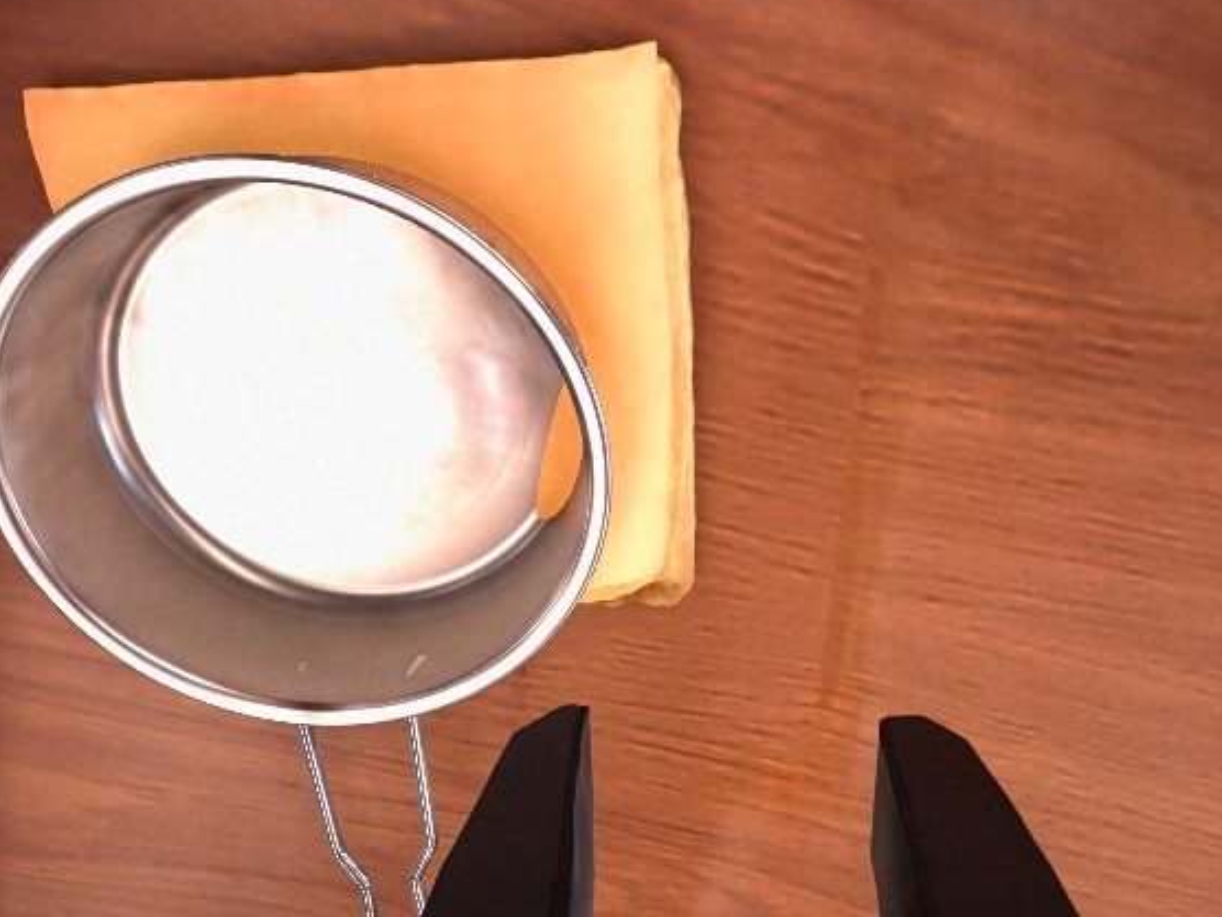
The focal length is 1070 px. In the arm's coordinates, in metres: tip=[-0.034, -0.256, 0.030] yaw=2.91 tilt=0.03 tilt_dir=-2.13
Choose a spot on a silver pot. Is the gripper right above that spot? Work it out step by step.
Silver pot: at (190, 361)
Where the gripper would land: (720, 527)
Offset right in the image ≈ -0.094 m
Offset up in the image ≈ 0.037 m
Image right, in the arm's axes = (cos(yaw), sin(yaw)) = (cos(2.91), sin(2.91)) = (-0.973, 0.230)
Image up, in the arm's axes = (-sin(yaw), cos(yaw)) = (-0.230, -0.973)
Move = offset right × image right + offset up × image up = -0.094 × (-0.973, 0.230) + 0.037 × (-0.230, -0.973) = (0.083, -0.058) m
New position = tip + move = (-0.034, -0.256) + (0.083, -0.058) = (0.049, -0.314) m
Length of the move = √(0.083² + (-0.058)²) = 0.101 m
Lined up (within 0.02 m)? 0.101 ≥ 0.02, so no
